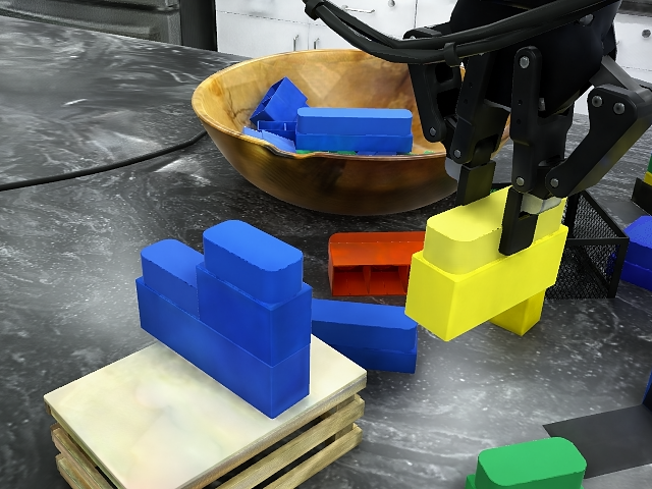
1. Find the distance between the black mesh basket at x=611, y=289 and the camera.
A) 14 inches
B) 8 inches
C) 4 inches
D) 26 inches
D) 26 inches
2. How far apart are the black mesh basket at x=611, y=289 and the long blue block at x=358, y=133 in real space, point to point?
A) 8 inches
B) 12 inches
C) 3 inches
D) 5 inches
B) 12 inches
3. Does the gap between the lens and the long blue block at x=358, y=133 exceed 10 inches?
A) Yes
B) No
A) Yes
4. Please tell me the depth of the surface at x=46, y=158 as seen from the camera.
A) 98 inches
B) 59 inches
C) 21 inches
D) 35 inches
D) 35 inches
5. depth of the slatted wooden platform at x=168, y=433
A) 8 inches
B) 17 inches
B) 17 inches
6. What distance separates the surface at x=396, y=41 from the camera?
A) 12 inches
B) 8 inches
A) 12 inches
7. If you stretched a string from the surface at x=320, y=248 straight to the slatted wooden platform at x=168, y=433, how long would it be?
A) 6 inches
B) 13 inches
B) 13 inches
